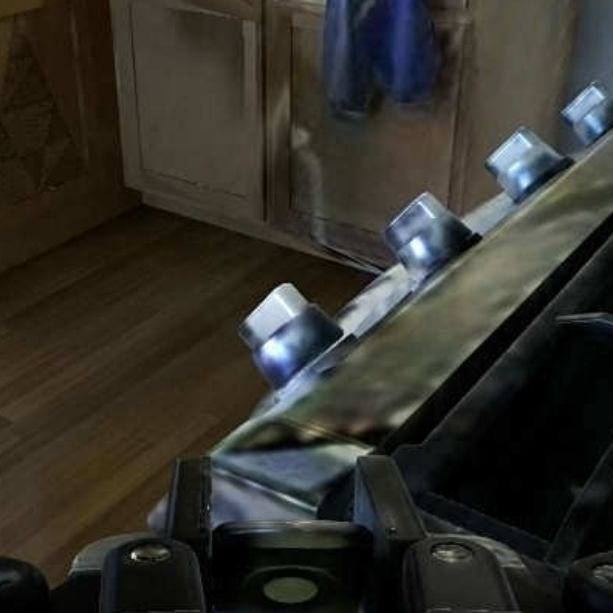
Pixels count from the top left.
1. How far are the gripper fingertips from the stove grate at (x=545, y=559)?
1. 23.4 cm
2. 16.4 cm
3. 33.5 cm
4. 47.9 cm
2.
